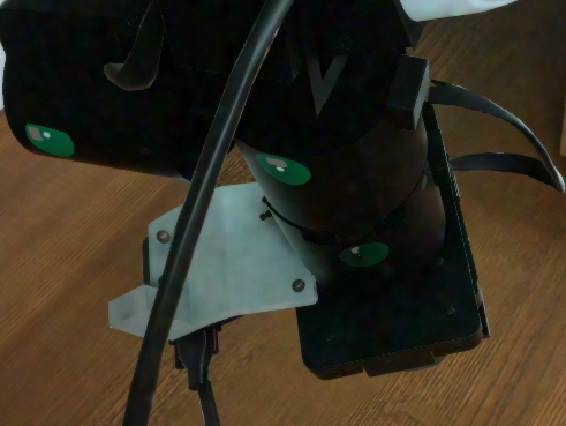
Question: Is the spot at (160, 169) farther from the camera than the spot at (111, 293)?
A: Yes
B: No
Answer: B

Question: Is the spot at (459, 223) less than 0.65 m out from the lens?
A: Yes
B: No
Answer: A

Question: what is distance of the spot at (234, 83) to the camera
A: 0.35 m
B: 0.81 m
C: 0.23 m
D: 0.53 m
Answer: C

Question: how much deeper in the frame is the spot at (422, 326) than the spot at (401, 72)
A: 0.08 m
B: 0.04 m
Answer: A

